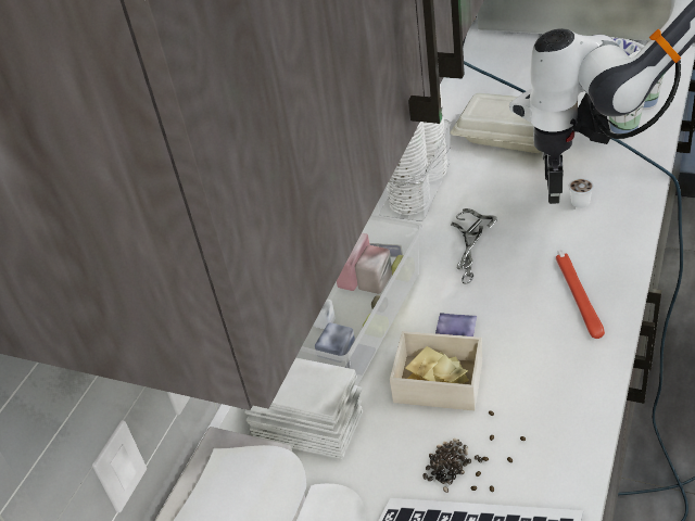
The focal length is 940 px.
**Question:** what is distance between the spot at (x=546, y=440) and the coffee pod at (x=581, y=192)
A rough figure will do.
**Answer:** Approximately 0.6 metres

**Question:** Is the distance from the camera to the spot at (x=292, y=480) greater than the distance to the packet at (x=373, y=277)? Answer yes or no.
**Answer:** No

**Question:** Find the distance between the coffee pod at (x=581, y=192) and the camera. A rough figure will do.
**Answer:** Approximately 1.9 metres

